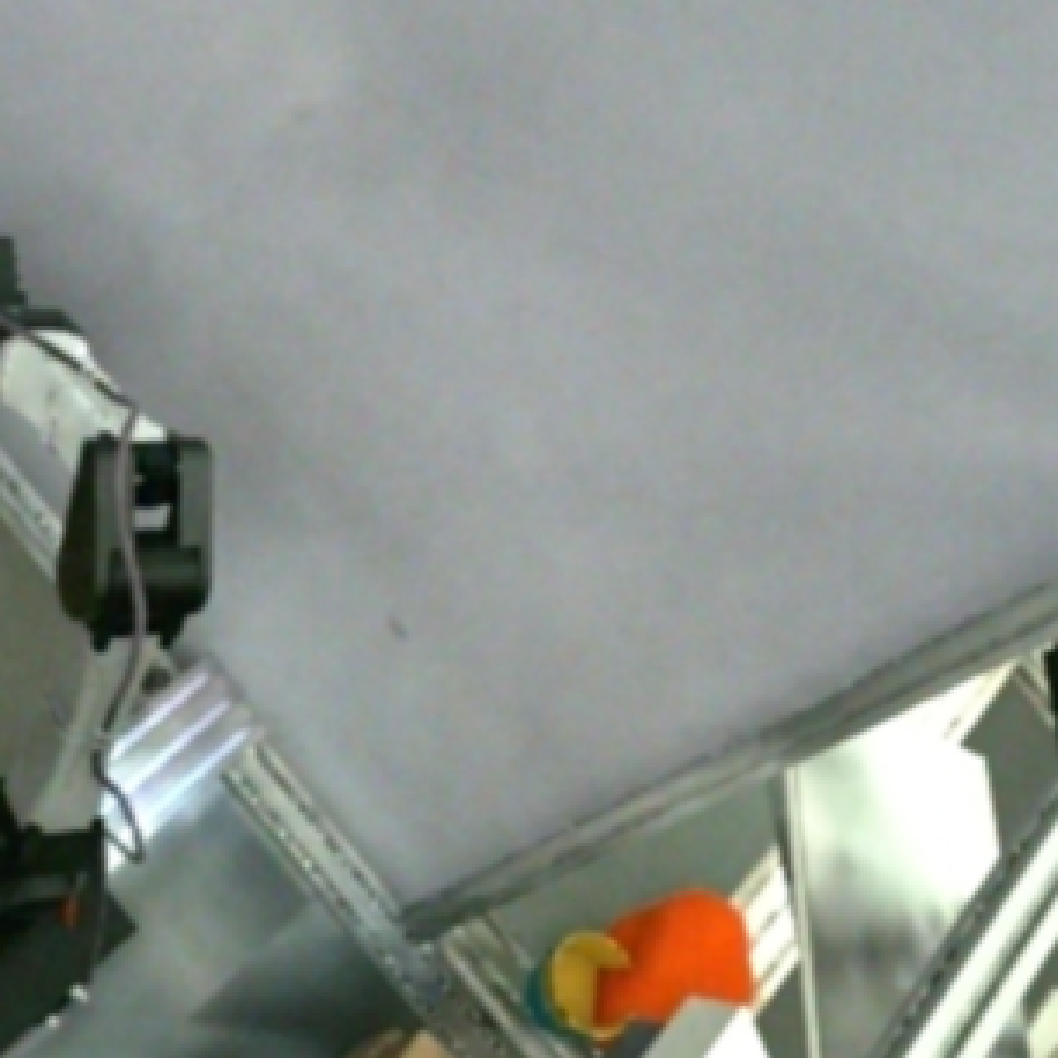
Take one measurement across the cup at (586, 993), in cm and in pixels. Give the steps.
Actual size: about 8.8 cm
Endpoints: (586, 933), (586, 1033)
Apparent size = 1033 - 933 = 100 px
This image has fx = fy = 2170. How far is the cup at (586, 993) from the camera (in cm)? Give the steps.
Depth = focal length * actual size / apparent size = 2170 * 8.8 / 100 = 191.0 cm
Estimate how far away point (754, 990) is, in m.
2.010
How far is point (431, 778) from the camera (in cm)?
182.6
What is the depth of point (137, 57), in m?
1.628
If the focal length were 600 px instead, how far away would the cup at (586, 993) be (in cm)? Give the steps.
Depth = focal length * actual size / apparent size = 600 * 8.8 / 100 = 52.8 cm
